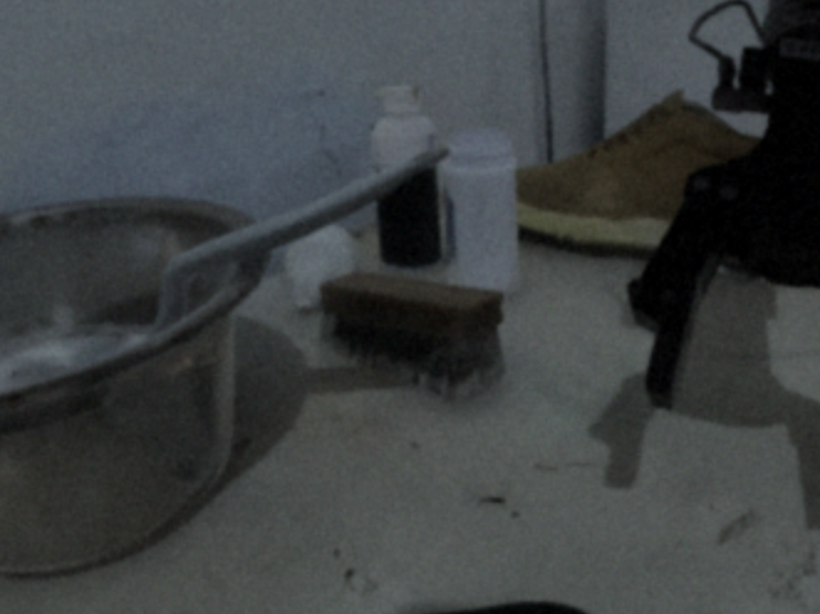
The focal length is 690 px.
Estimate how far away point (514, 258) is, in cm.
44.4
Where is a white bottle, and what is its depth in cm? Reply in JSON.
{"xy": [491, 179], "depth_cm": 42.0}
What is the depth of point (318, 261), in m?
0.427
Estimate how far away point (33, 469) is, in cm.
16.8
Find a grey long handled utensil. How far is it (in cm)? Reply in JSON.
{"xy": [271, 231], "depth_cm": 23.5}
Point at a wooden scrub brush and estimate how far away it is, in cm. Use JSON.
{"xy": [385, 325], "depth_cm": 34.0}
